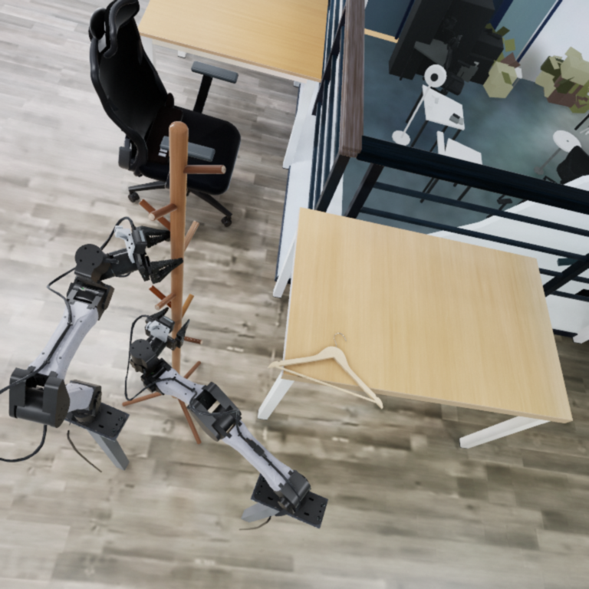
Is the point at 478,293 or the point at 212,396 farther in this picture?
the point at 478,293

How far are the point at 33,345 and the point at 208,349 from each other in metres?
0.857

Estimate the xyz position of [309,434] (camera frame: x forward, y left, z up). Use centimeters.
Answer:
(233.1, -7.7, -72.3)

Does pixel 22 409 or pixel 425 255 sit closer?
pixel 22 409

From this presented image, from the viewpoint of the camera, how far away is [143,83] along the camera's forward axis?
2309 mm

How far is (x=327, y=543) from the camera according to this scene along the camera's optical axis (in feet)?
6.914

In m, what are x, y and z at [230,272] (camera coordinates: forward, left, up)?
(2.685, 0.381, 0.130)

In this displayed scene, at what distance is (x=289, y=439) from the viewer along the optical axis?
7.530 feet

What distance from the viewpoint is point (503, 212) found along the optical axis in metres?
2.288

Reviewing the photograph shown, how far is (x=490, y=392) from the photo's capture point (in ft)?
5.965

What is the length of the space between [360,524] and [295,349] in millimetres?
1062

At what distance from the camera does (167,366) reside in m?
1.295

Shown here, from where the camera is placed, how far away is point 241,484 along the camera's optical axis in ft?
7.042

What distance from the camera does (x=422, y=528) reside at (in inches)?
87.92

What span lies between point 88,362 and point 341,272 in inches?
52.98

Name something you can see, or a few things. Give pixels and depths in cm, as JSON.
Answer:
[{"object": "black office chair", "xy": [120, 78], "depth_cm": 217.1}, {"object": "light wooden clothes hanger", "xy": [323, 356], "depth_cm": 171.3}, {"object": "brown wooden coat rack", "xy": [176, 310], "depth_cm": 135.7}]

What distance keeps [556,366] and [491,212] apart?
80.9cm

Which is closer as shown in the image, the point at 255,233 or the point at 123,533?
the point at 123,533
